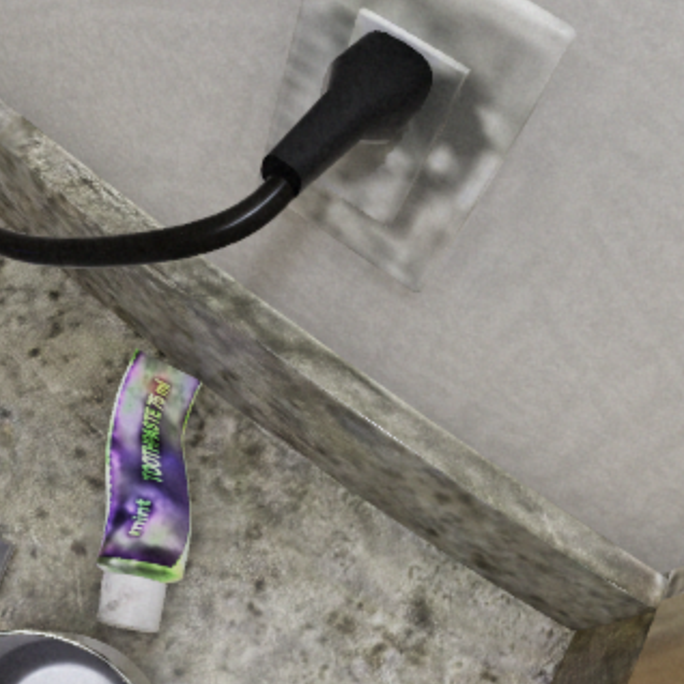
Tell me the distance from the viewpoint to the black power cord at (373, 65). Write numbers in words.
One hundred fifty-nine millimetres
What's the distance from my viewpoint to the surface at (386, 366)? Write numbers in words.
Two hundred ninety-five millimetres
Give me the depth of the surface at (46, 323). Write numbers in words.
Three hundred fifty-five millimetres
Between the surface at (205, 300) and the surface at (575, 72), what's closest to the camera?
The surface at (575, 72)
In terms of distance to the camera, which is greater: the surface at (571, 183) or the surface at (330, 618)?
The surface at (330, 618)
